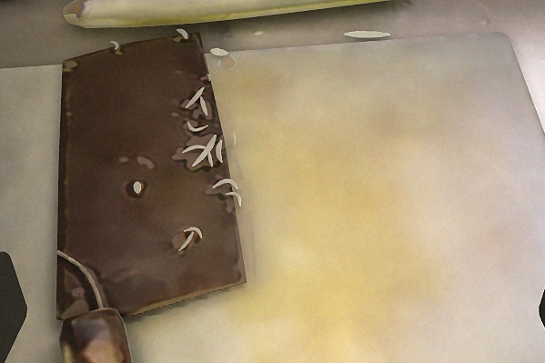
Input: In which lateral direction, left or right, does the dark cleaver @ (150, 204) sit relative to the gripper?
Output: left
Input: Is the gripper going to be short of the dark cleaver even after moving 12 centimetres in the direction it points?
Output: yes
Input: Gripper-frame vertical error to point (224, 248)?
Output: down 8.8 centimetres
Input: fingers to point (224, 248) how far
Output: 19.2 centimetres
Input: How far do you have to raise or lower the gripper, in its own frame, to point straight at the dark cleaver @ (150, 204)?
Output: down 6.6 centimetres
